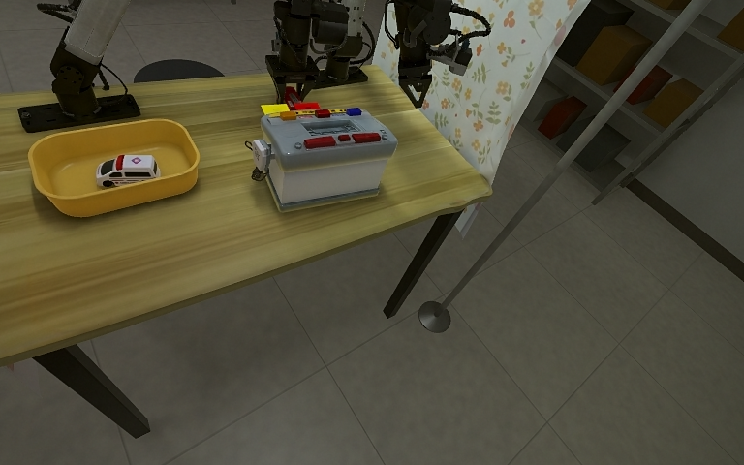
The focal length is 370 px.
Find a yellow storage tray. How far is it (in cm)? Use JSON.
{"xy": [62, 158], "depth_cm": 67.2}
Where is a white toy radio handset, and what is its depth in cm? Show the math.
Pixel: (260, 146)
Edges: (261, 139), (261, 170)
Apparent size = 170 - 139 = 31 px
Real size ≈ 5.4 cm
Depth = focal length × real size / apparent size = 370 × 5.4 / 31 = 64.5 cm
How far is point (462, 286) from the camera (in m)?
1.325
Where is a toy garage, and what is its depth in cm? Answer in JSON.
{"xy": [325, 146], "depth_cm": 65.3}
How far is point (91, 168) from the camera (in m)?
0.693
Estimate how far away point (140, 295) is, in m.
0.574
